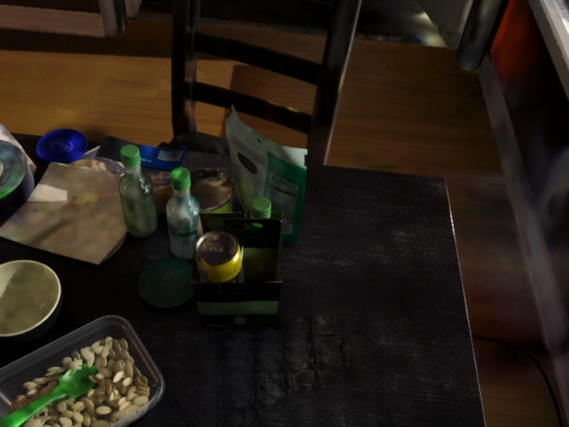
**So how far away from us is the brown paper napkin at (x=70, y=204) in this picture? I need it in millimetres. Number only.**
933

**What's the as-the-crow-flies distance from the green round lid at (x=160, y=277) to the standing pouch at (x=258, y=164)? I need it in millimetres. Number only.**
219

**how much behind the spot at pixel (x=266, y=333) is the chair at (x=304, y=70)
I need it in millimetres. Number only.**
476

**Checking: how far is the green round lid at (x=160, y=277) from my camera right now? I need it in millimetres. Number only.**
856

**I'm wondering how far the chair at (x=304, y=70) is from the brown paper napkin at (x=70, y=204). I need it in millimetres. Number only.**
607

